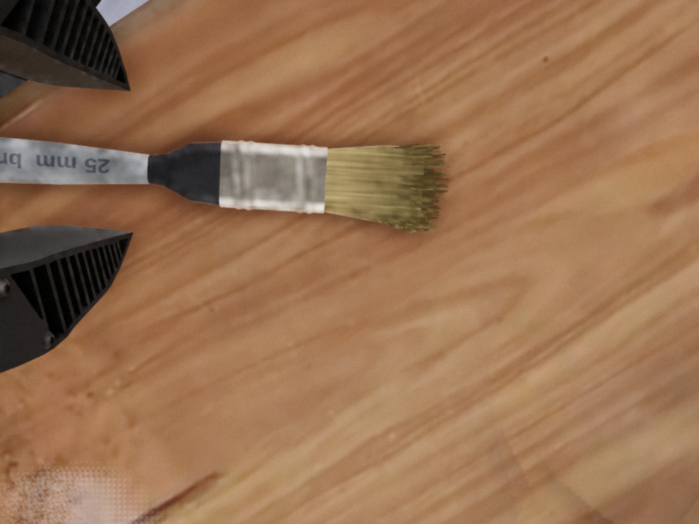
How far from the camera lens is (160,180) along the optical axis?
0.186 m

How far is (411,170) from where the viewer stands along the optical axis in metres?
0.191

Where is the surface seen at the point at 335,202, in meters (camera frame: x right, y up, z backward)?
(-0.005, 0.019, -0.189)

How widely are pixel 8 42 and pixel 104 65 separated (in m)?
0.033

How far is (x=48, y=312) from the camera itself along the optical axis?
142 mm

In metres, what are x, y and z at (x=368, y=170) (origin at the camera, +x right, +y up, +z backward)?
(0.006, 0.029, -0.188)

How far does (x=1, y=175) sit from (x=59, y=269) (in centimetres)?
6.5

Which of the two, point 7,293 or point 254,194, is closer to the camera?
point 7,293

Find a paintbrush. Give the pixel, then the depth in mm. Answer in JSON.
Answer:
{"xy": [360, 182], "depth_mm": 189}

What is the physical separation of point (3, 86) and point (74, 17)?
0.557 m

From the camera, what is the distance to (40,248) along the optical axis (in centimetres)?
14.2

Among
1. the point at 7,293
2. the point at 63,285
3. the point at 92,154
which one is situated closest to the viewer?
the point at 7,293

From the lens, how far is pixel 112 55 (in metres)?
0.158

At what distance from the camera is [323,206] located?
7.46 inches

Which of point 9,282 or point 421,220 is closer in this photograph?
point 9,282

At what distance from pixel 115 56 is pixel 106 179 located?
1.65 inches

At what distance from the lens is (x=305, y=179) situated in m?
0.188

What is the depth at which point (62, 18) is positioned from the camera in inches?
5.31
